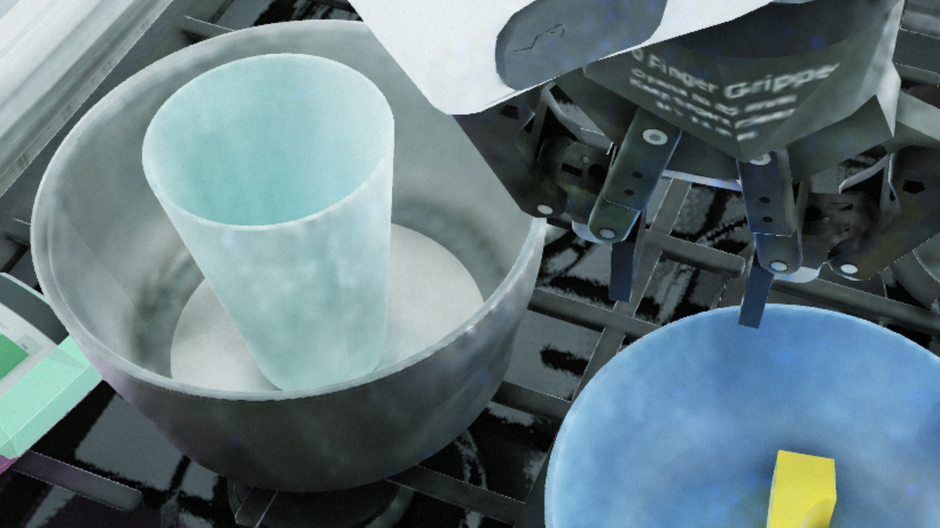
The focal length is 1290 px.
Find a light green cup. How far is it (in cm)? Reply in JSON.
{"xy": [233, 174], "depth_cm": 50.8}
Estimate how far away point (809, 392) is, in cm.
50.9
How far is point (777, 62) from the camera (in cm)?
25.3
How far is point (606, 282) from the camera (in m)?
0.662
